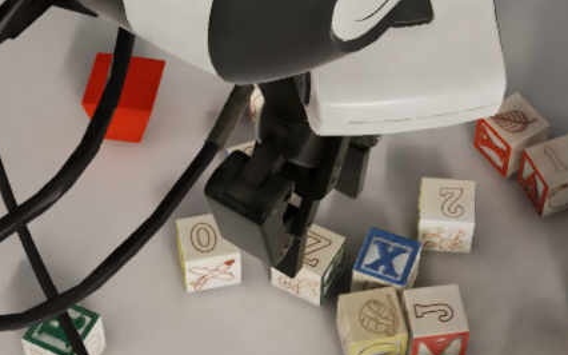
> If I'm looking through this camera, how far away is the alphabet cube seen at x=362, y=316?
29.6 inches.
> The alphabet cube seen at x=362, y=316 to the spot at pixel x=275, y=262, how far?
6.8 inches.
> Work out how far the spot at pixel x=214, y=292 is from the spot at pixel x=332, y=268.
2.7 inches.
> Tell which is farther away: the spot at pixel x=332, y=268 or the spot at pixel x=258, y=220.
The spot at pixel x=332, y=268.
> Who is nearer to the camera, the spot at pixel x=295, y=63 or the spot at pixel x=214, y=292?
The spot at pixel x=295, y=63.
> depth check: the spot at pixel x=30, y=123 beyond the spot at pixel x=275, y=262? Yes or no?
Yes.
